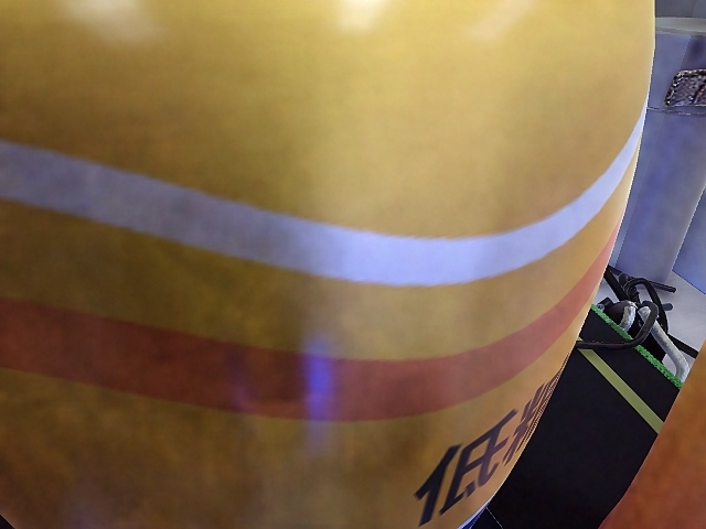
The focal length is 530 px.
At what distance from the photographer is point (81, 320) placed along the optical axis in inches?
0.92

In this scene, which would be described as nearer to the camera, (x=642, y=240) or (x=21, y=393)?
(x=21, y=393)

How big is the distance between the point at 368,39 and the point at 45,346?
2.0cm

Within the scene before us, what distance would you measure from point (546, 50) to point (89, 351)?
0.025 m

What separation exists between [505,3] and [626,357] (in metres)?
0.294

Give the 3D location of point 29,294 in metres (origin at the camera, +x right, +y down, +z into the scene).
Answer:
(-0.014, 0.001, 0.023)

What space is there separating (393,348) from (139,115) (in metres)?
0.016

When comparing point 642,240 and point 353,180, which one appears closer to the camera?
point 353,180

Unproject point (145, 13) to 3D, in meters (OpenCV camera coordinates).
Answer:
(-0.007, -0.009, 0.019)

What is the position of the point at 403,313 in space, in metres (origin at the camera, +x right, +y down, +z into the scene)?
(0.002, 0.002, 0.026)

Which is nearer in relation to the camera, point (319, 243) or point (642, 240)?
point (319, 243)

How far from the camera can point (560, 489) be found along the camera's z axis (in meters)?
0.212

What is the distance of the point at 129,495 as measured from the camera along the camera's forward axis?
0.030 metres

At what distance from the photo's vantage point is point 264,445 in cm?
2.8

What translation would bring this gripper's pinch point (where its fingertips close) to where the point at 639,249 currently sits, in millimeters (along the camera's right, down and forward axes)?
(243, -52, 323)

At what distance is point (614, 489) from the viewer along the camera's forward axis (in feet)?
0.694

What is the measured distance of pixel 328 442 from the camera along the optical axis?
0.029m

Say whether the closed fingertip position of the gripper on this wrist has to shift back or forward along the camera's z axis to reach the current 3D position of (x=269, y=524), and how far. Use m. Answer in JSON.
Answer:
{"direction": "back", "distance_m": 0.073}

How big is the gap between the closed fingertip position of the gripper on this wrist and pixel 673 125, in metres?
0.386

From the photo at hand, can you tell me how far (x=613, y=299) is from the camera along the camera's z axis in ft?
1.447

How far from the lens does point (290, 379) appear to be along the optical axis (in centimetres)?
2.6

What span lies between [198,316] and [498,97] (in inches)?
0.64

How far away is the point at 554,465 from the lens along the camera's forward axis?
221mm
